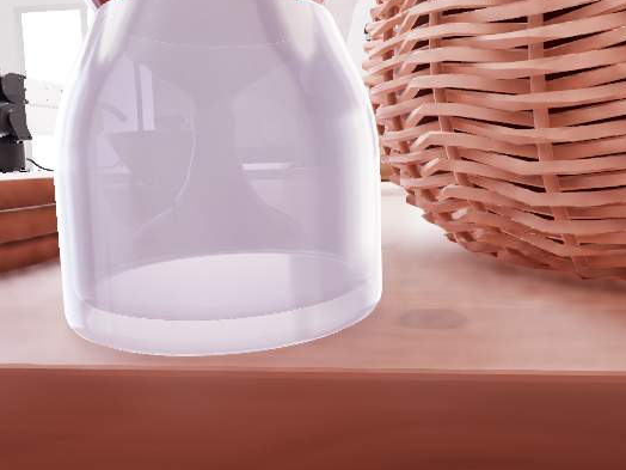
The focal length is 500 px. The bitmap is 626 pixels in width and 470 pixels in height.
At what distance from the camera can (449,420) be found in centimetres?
8.7

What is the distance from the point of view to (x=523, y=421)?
8.6 cm

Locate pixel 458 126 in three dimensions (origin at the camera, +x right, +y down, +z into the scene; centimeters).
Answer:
(3.8, -2.9, 13.3)

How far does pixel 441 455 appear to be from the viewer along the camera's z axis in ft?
0.290

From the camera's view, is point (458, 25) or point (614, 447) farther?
point (458, 25)

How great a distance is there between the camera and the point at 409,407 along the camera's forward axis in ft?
0.288

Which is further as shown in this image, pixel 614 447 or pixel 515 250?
pixel 515 250

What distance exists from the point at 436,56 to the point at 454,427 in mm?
86

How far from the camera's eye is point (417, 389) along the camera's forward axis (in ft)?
0.285

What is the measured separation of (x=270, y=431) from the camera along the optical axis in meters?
0.090

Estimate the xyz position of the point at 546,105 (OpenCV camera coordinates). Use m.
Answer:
(0.050, -0.028, 0.108)

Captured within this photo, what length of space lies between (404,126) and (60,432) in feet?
0.401

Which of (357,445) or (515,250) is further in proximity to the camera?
(515,250)

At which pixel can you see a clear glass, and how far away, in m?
(176, 197), 0.088 m

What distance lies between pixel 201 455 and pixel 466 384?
0.158 ft

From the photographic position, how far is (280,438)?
0.090 metres

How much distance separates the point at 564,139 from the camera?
108mm

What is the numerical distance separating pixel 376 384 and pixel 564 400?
3.1cm
